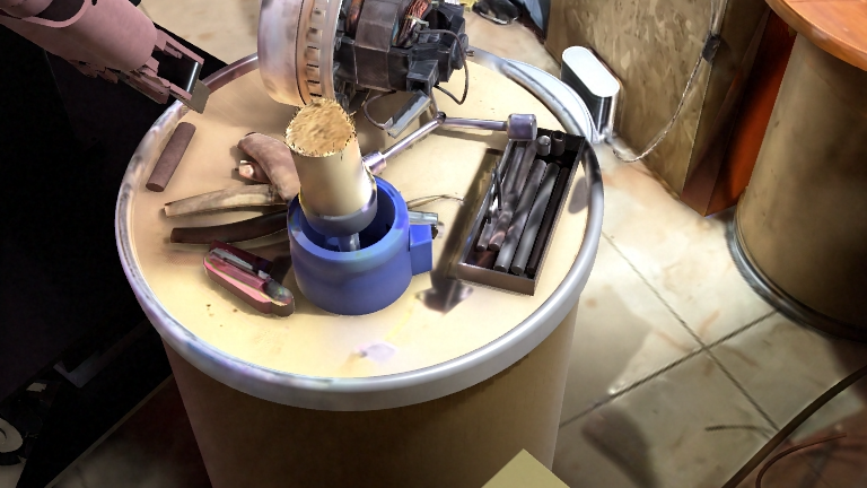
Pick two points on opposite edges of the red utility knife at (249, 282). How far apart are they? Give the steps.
Physical span ≈ 2.6 cm
Edge pixels: (239, 298), (258, 270)
Span in the image = √((258 − 239)² + (298 − 270)²) = 34 px
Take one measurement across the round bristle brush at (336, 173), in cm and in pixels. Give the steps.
Physical span ≈ 4.6 cm
Edge pixels: (300, 186), (363, 164)
Span in the image = √((363 − 300)² + (186 − 164)²) = 67 px
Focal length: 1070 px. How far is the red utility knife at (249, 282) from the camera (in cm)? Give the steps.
Distance = focal length × physical span / span in the image = 1070 × 2.6 / 34 = 81.8 cm
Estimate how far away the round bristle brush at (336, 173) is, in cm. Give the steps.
Distance = focal length × physical span / span in the image = 1070 × 4.6 / 67 = 73.5 cm
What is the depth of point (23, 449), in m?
1.339
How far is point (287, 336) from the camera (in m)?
0.789
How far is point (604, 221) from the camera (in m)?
1.632
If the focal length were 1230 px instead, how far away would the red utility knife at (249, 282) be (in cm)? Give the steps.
Distance = focal length × physical span / span in the image = 1230 × 2.6 / 34 = 94.1 cm
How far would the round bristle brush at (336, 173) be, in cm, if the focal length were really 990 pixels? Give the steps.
Distance = focal length × physical span / span in the image = 990 × 4.6 / 67 = 68.0 cm
